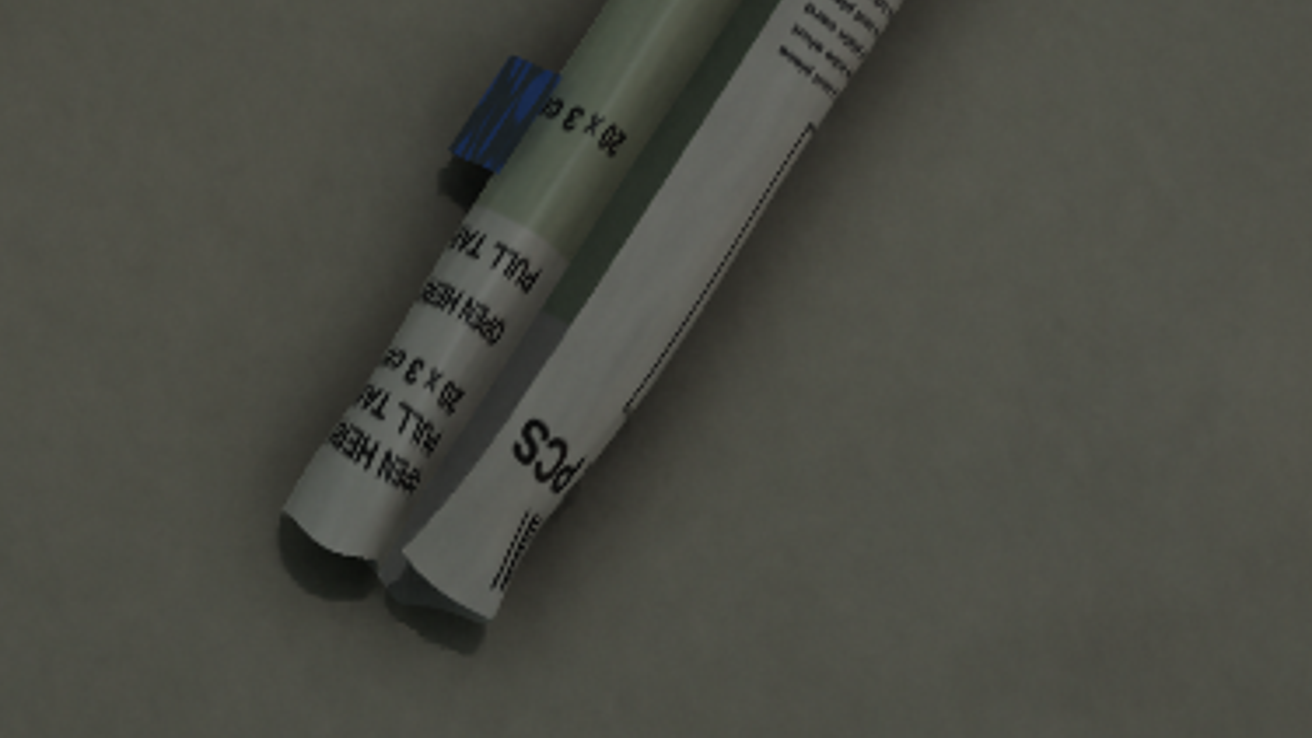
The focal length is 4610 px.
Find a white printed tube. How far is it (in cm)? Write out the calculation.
Position in the image: (425, 452)
Edge pixels: (594, 19), (800, 153)
Apparent size = sqrt((800 - 594)**2 + (153 - 19)**2) = 246 px
Physical size ~ 2.5 cm
Distance from the camera = focal length * physical size / apparent size = 4610 * 2.5 / 246 = 46.8 cm
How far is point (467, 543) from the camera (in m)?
0.455
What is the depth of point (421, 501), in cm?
46.7
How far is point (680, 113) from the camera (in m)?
0.476
